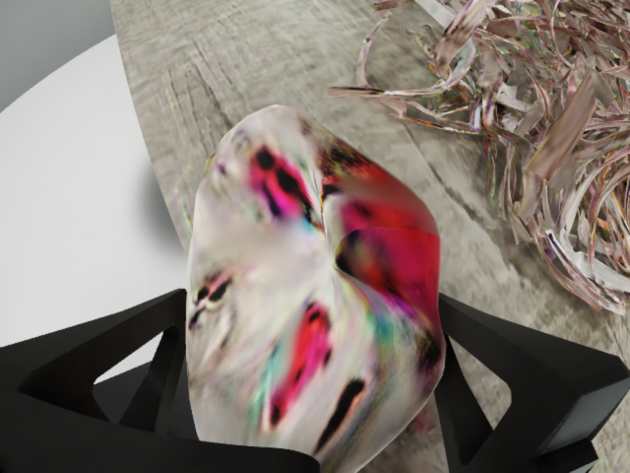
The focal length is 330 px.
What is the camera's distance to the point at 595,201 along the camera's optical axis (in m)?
0.153

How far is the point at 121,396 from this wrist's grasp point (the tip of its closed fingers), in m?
0.751

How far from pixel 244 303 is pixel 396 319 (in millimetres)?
46

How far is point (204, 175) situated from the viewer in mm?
109

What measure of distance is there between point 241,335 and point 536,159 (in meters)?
0.139

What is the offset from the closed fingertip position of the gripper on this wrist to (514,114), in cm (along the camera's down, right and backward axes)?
(-10.5, 13.5, -6.1)

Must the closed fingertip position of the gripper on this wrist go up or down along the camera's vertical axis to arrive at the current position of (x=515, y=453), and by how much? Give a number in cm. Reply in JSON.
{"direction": "down", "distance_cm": 2.2}

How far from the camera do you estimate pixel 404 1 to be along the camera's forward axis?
0.202 m

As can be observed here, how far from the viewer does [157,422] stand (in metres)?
0.083

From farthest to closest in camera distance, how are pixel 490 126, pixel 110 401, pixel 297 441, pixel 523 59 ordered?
pixel 110 401 → pixel 523 59 → pixel 490 126 → pixel 297 441

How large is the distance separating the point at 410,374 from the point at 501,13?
10.94 inches

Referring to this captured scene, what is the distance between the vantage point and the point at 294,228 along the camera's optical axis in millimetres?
101

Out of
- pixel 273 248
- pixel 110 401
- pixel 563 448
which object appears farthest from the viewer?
pixel 110 401

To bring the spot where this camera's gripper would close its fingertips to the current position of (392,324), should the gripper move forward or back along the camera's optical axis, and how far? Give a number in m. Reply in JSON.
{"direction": "back", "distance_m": 0.035}

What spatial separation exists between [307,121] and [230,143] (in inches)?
1.07

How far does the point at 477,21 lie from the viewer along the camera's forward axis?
0.435ft

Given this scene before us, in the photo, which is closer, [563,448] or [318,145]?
[563,448]

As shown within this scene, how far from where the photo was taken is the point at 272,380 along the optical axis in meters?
0.087

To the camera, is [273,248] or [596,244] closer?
[273,248]

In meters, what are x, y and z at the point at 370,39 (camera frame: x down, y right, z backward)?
(-0.128, 0.036, -0.184)

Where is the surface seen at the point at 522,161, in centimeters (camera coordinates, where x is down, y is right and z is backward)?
(-3.5, 9.8, -13.0)

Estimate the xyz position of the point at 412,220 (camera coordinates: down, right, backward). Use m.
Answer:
(-0.005, 0.029, -0.094)

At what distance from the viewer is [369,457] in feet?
0.258

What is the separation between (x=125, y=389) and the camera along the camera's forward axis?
24.19 inches

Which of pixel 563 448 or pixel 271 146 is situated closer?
pixel 563 448
